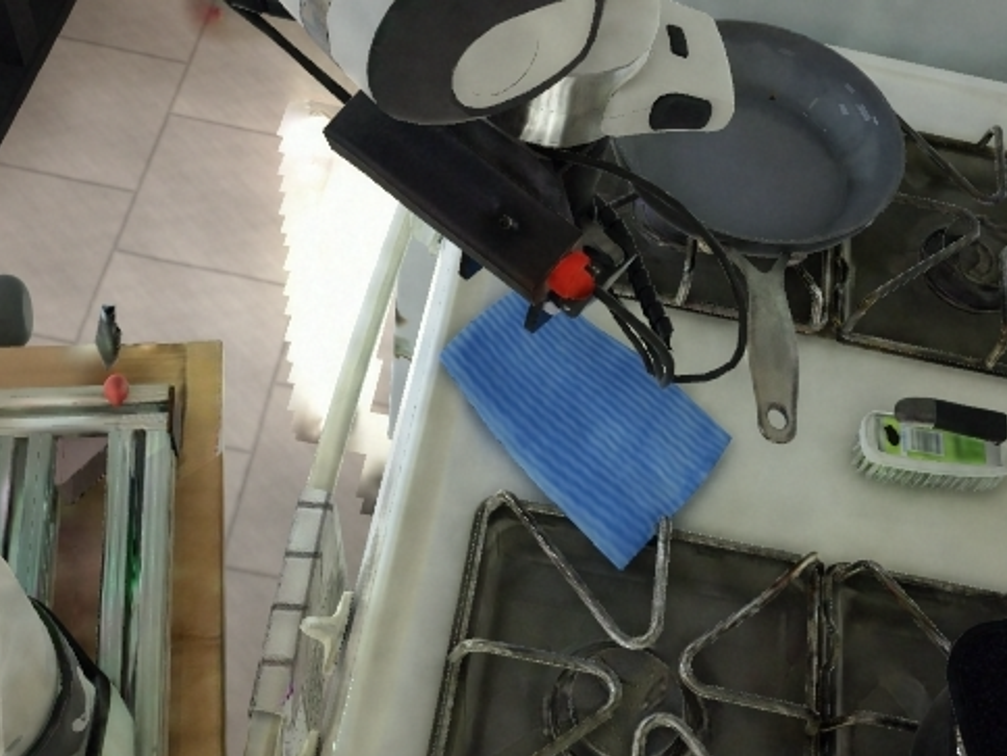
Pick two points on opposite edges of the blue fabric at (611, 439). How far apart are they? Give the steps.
Physical span ≈ 18.2 cm
Opposite edges: (484, 312), (680, 508)
Apparent span = √((680 − 484)² + (508 − 312)²) = 277 px
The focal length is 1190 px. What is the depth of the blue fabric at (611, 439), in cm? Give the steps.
Distance from the camera = focal length × physical span ÷ apparent span = 1190 × 18.2 ÷ 277 = 78.2 cm
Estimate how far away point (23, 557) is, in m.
0.758
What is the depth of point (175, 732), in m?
0.753
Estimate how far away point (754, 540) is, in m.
0.753
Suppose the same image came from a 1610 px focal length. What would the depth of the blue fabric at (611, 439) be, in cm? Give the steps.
Distance from the camera = focal length × physical span ÷ apparent span = 1610 × 18.2 ÷ 277 = 105.8 cm
